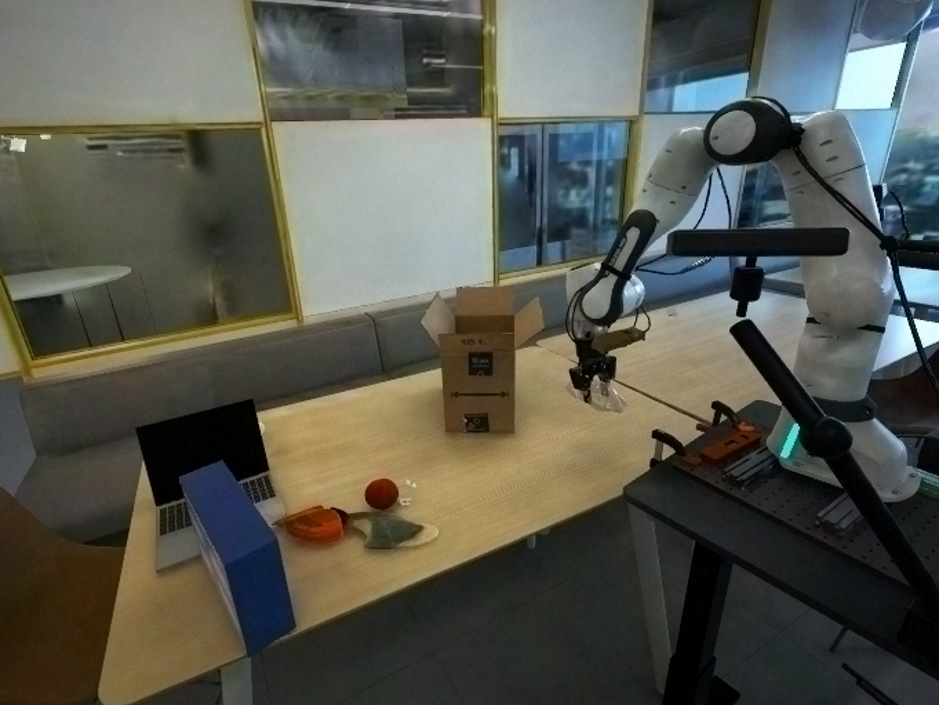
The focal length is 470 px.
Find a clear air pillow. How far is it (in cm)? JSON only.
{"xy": [606, 396], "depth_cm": 118.6}
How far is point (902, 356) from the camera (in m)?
1.728
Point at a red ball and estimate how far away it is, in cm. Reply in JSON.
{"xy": [378, 494], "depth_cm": 107.8}
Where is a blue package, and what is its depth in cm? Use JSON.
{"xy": [241, 577], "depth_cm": 73.8}
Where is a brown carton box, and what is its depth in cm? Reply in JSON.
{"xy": [468, 345], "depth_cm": 128.8}
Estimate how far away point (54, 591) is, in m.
1.283
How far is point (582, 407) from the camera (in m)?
1.515
